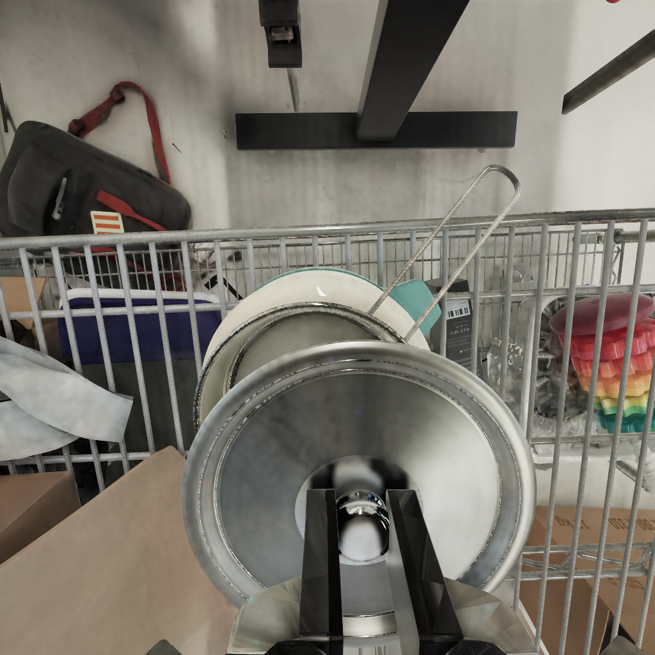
The small silver saucepan at x=251, y=350 appears at a camera distance of 17cm.
Checking the spot at x=517, y=156 against the spot at x=277, y=389, the one with less depth is the spot at x=277, y=389.
Comparing how far the spot at x=336, y=601 and the spot at x=169, y=528 are from the camera, the nearer is the spot at x=336, y=601.
From the viewpoint of this photo, the spot at x=536, y=144 is 86cm away.
